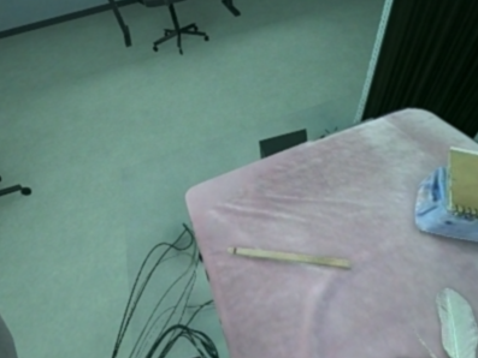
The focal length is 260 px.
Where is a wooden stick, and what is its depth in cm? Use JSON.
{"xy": [340, 263], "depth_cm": 47.3}
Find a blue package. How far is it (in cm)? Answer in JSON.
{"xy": [437, 218], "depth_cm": 44.2}
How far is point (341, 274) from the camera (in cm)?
47.2
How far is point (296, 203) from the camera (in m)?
0.576
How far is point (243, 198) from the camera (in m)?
0.603
